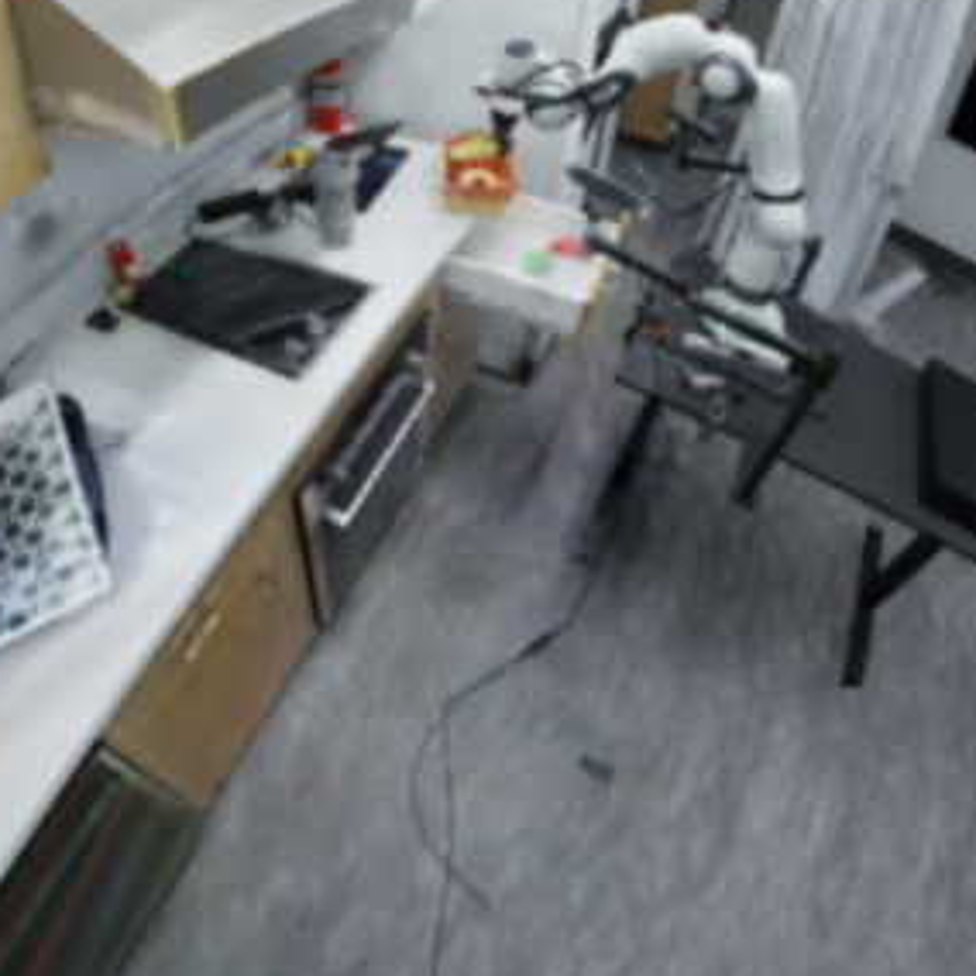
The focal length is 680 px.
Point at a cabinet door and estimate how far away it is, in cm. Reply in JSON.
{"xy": [231, 692], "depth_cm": 130.2}
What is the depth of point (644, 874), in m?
1.40
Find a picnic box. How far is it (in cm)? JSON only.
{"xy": [503, 194], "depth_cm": 150.5}
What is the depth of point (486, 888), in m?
1.39
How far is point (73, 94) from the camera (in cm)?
63.4
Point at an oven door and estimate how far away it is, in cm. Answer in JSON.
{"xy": [372, 503], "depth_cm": 166.2}
